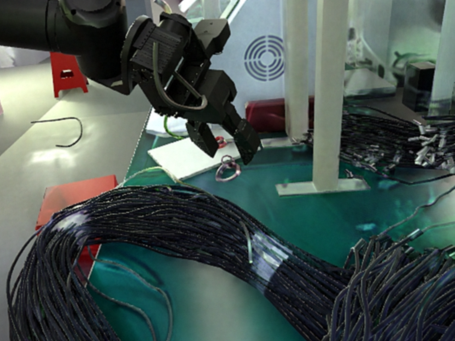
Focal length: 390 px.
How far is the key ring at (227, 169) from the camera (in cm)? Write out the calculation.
Real span ≈ 3.6 cm
Endpoints: (220, 167), (239, 174)
Span in the image = √((239 − 220)² + (174 − 167)²) = 20 px
Distance from the camera = focal length × real span / span in the image = 390 × 3.6 / 20 = 70.2 cm
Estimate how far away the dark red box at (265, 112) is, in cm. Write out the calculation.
Real span ≈ 7.0 cm
Endpoints: (264, 100), (267, 133)
Span in the image = √((267 − 264)² + (133 − 100)²) = 33 px
Distance from the camera = focal length × real span / span in the image = 390 × 7.0 / 33 = 82.7 cm
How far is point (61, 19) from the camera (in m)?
0.452
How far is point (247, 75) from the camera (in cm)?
79.5
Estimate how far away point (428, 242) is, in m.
0.470
